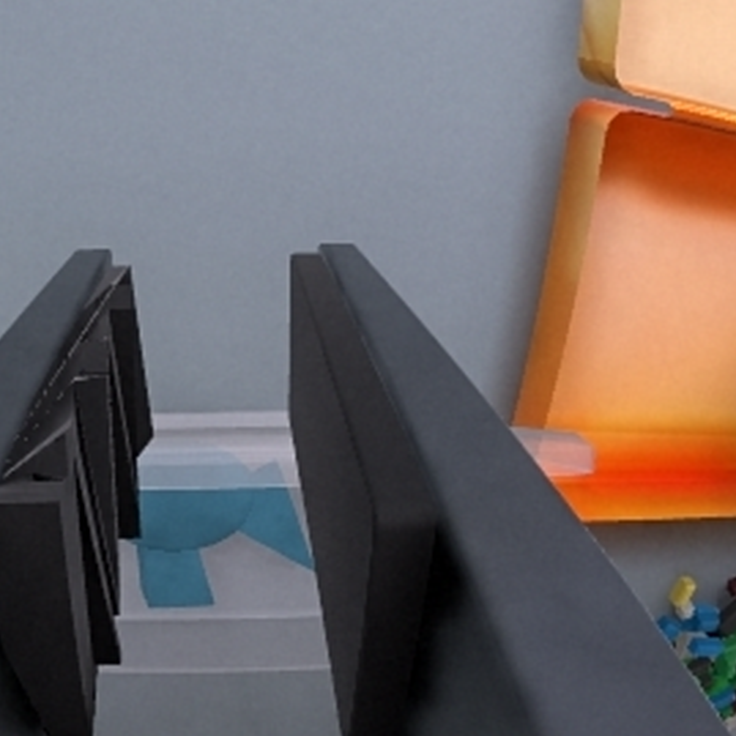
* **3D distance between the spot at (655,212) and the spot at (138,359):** 13.1 centimetres
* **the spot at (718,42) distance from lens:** 15.0 centimetres
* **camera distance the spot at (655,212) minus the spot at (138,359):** 9.2 centimetres
